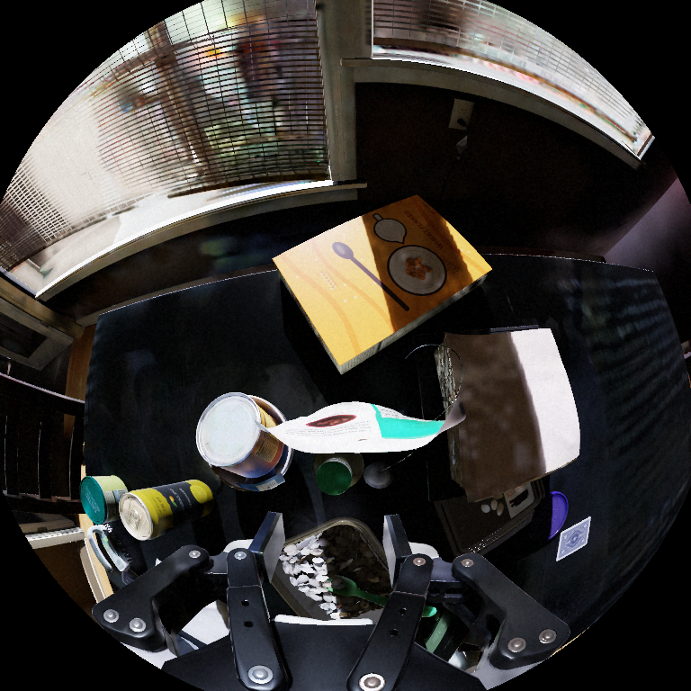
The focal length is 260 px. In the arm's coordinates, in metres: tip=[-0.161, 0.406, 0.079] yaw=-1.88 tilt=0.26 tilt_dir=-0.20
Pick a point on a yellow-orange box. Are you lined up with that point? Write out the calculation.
Yellow-orange box: at (399, 282)
Spot straight below the gripper: (341, 488)
Gap right in the picture ~ 0.077 m
Gap up in the picture ~ 0.250 m
Picture right, in the arm's axes = (cos(yaw), sin(yaw)) = (cos(-1.88), sin(-1.88)) = (-0.304, -0.953)
Picture up, in the arm's axes = (-sin(yaw), cos(yaw)) = (0.953, -0.304)
Move = gap right * picture right + gap up * picture up = 0.077 * (-0.304, -0.953) + 0.250 * (0.953, -0.304) = (0.215, -0.149) m
New position = tip + move = (-0.161, 0.406) + (0.215, -0.149) = (0.054, 0.257) m
Length of the move = sqrt(0.215**2 + (-0.149)**2) = 0.262 m
Lined up (within 0.02 m)? 0.262 >= 0.02, so no
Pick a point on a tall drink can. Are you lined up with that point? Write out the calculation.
Tall drink can: at (141, 517)
Spot straight below the gripper: (341, 488)
Gap right in the picture ~ -0.205 m
Gap up in the picture ~ -0.059 m
Picture right, in the arm's axes = (cos(yaw), sin(yaw)) = (cos(-1.88), sin(-1.88)) = (-0.304, -0.953)
Picture up, in the arm's axes = (-sin(yaw), cos(yaw)) = (0.953, -0.304)
Move = gap right * picture right + gap up * picture up = -0.205 * (-0.304, -0.953) + (-0.059) * (0.953, -0.304) = (0.006, 0.213) m
New position = tip + move = (-0.161, 0.406) + (0.006, 0.213) = (-0.155, 0.619) m
Length of the move = sqrt(0.006**2 + 0.213**2) = 0.213 m
Lined up (within 0.02 m)? 0.213 >= 0.02, so no
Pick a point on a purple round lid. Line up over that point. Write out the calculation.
Purple round lid: at (549, 512)
Spot straight below the gripper: (341, 488)
Gap right in the picture ~ 0.327 m
Gap up in the picture ~ -0.113 m
Picture right, in the arm's axes = (cos(yaw), sin(yaw)) = (cos(-1.88), sin(-1.88)) = (-0.304, -0.953)
Picture up, in the arm's axes = (-sin(yaw), cos(yaw)) = (0.953, -0.304)
Move = gap right * picture right + gap up * picture up = 0.327 * (-0.304, -0.953) + (-0.113) * (0.953, -0.304) = (-0.207, -0.277) m
New position = tip + move = (-0.161, 0.406) + (-0.207, -0.277) = (-0.368, 0.129) m
Length of the move = sqrt((-0.207)**2 + (-0.277)**2) = 0.346 m
Already lined up (within 0.02 m)? 0.346 >= 0.02, so no
